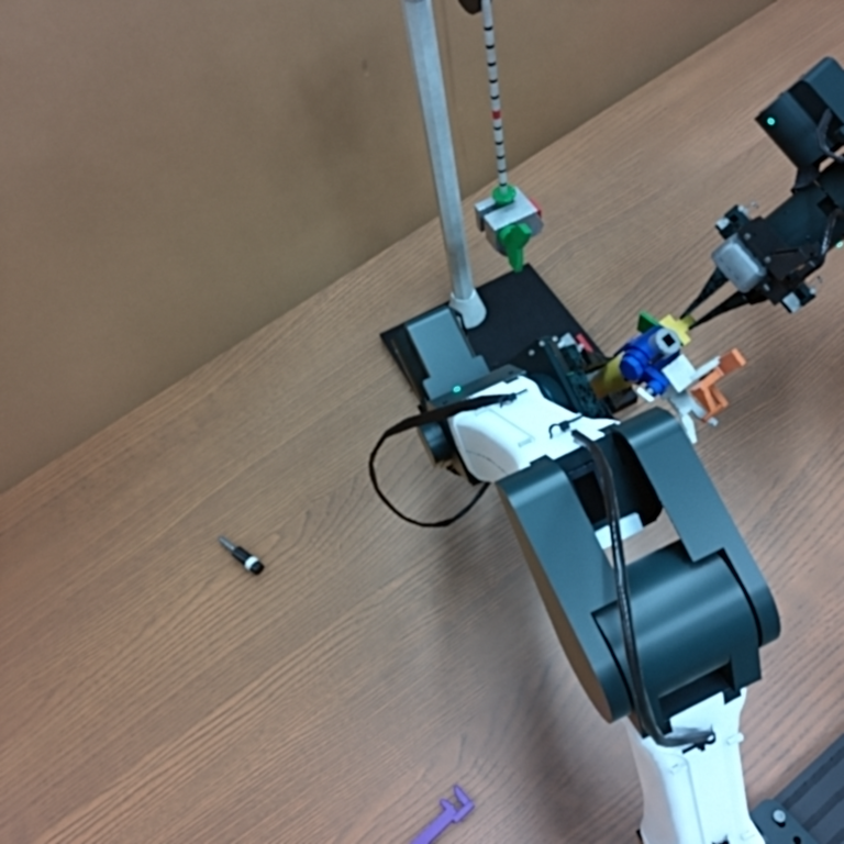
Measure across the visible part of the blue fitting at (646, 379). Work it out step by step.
Real span ≈ 4.6 cm
Edge pixels: (622, 355), (661, 395)
Span in the image = sqrt((661 - 622)^2 + (395 - 355)^2) = 56 px
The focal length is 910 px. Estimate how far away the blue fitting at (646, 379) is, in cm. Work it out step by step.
Depth = focal length * real span / span in the image = 910 * 4.6 / 56 = 74.8 cm
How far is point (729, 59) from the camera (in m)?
1.257
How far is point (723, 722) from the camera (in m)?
0.459
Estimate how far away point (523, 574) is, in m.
0.883
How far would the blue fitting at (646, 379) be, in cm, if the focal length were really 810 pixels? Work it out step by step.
Depth = focal length * real span / span in the image = 810 * 4.6 / 56 = 66.5 cm
